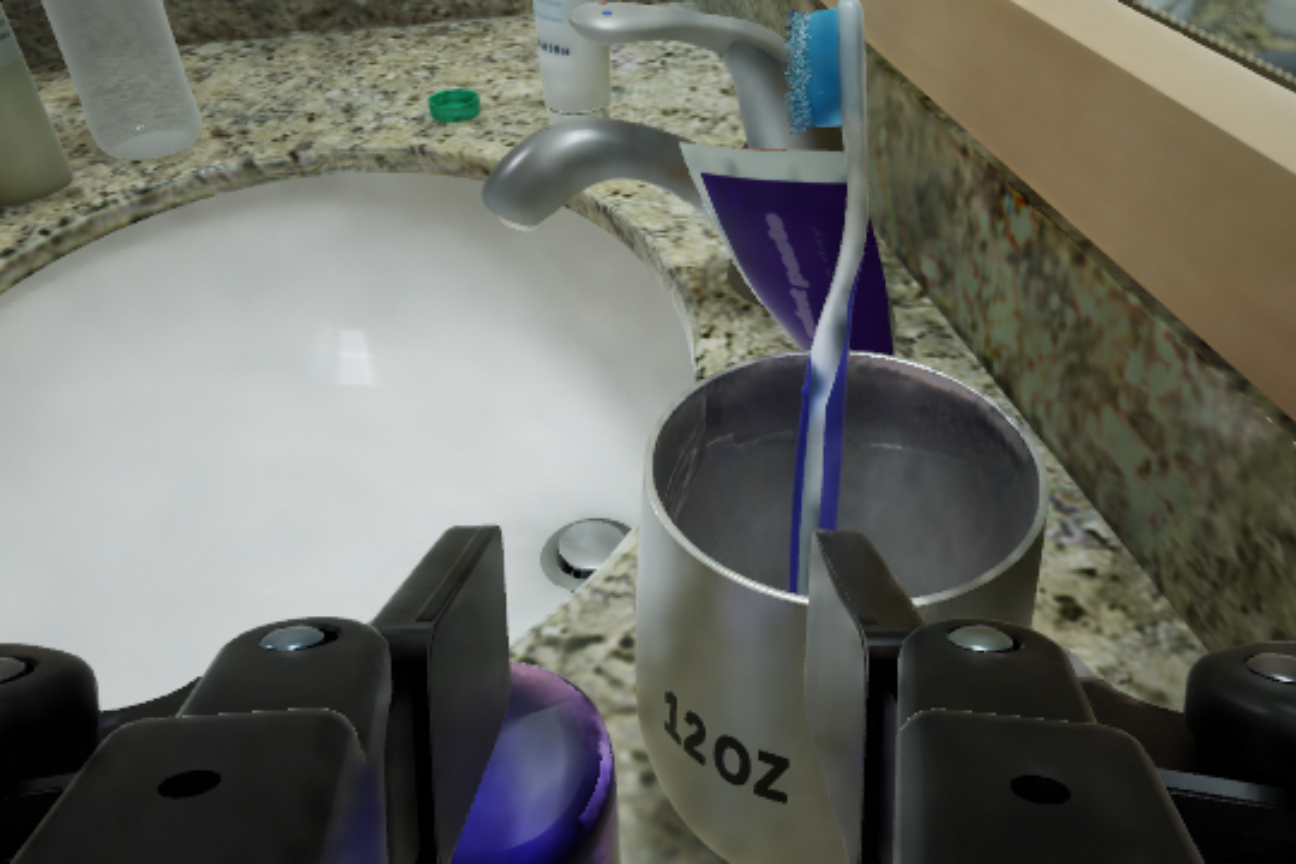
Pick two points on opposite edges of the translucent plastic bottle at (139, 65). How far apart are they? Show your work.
Real size ~ 5.9 cm
Opposite edges: (74, 87), (179, 52)
Size in pixels = sqrt((179 - 74)**2 + (87 - 52)**2) = 111 px
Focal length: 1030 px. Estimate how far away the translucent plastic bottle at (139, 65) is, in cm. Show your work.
Distance from the camera = focal length * real size / size in pixels = 1030 * 5.9 / 111 = 54.7 cm
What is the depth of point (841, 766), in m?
0.093
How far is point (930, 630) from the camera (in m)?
0.075
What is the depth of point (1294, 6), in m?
0.255
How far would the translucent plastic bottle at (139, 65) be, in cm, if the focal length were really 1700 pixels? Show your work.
Distance from the camera = focal length * real size / size in pixels = 1700 * 5.9 / 111 = 90.4 cm
